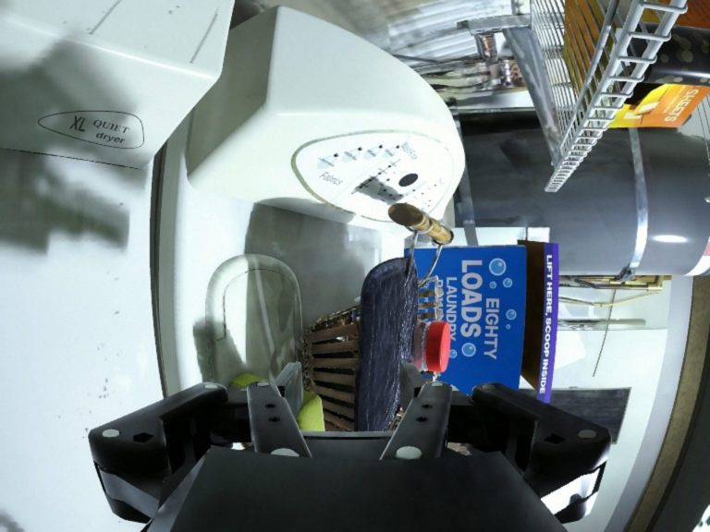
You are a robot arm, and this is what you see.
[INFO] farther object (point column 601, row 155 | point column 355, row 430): point column 601, row 155
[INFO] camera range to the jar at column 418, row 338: 15.1 inches
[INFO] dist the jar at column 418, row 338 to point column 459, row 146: 9.1 inches
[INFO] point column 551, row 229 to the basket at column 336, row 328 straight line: 29.8 inches
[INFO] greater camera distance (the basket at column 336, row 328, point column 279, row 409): the basket at column 336, row 328
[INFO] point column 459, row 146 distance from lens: 13.9 inches
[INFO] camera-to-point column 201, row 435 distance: 4.2 inches
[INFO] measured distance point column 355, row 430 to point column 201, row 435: 6.2 inches
